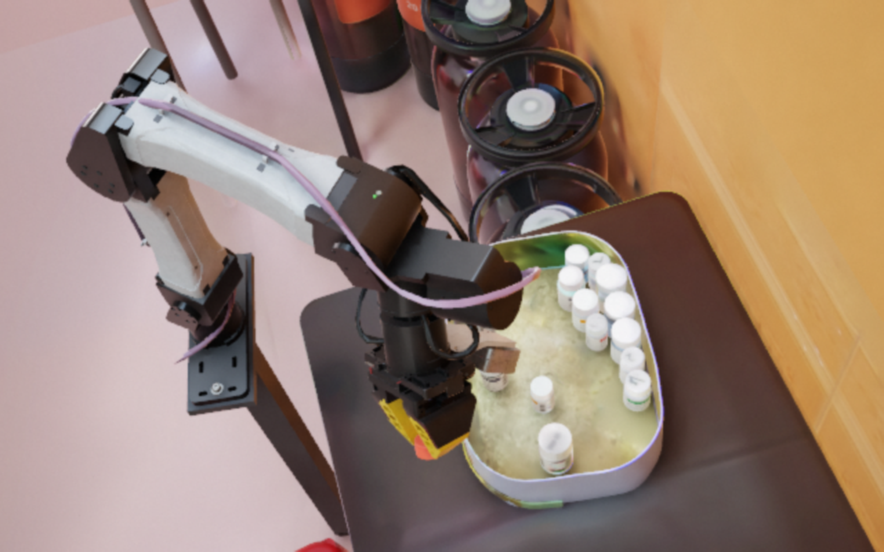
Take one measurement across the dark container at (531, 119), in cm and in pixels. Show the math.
Real span ≈ 21.9 cm
Endpoints: (462, 132), (603, 106)
Span in the image = √((603 - 462)² + (132 - 106)²) = 143 px
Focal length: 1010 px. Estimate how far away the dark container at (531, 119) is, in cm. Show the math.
Distance = focal length × real span / span in the image = 1010 × 21.9 / 143 = 154.7 cm
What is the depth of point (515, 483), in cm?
102.0
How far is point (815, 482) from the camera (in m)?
1.051
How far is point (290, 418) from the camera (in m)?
1.444
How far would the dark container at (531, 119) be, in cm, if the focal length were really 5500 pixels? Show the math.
Distance = focal length × real span / span in the image = 5500 × 21.9 / 143 = 842.3 cm
